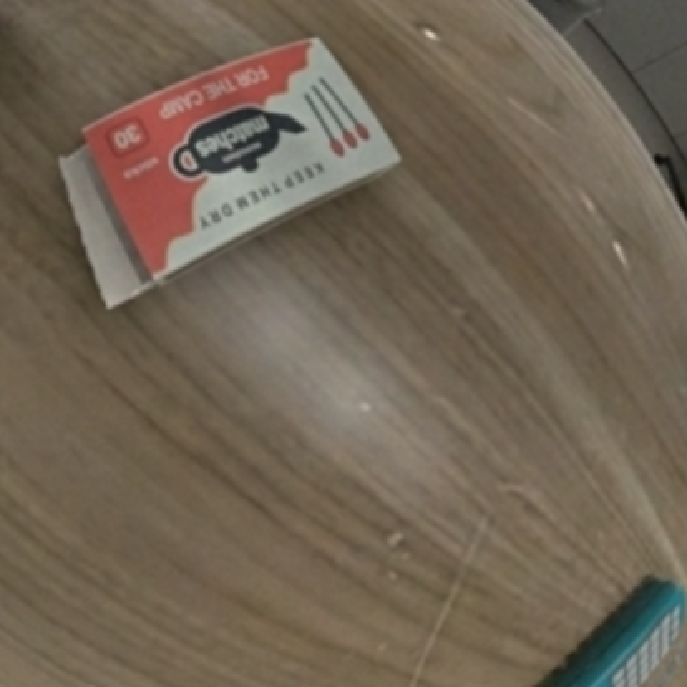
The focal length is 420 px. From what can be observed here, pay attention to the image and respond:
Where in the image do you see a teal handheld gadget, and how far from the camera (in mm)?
(588,674), 104 mm

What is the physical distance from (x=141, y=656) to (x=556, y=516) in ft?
0.398

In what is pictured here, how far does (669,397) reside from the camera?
131 millimetres

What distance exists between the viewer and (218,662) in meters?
0.079

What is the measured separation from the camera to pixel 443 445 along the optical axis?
9.7 cm

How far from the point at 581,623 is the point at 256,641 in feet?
0.407

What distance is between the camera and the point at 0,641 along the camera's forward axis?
0.199 feet

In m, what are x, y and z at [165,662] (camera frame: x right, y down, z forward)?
(-0.042, 0.078, 0.075)

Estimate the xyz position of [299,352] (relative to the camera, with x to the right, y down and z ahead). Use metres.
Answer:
(-0.009, 0.002, 0.086)

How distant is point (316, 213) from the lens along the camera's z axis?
8.7 centimetres

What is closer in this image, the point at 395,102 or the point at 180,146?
the point at 180,146

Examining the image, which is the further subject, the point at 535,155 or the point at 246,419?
the point at 535,155

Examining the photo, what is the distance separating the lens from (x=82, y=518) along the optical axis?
0.232 feet

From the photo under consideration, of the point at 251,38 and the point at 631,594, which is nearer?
the point at 251,38

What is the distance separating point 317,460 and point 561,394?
0.238ft

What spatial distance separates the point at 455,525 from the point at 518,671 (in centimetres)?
7.9

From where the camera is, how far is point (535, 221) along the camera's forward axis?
107mm

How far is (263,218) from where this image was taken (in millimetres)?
71
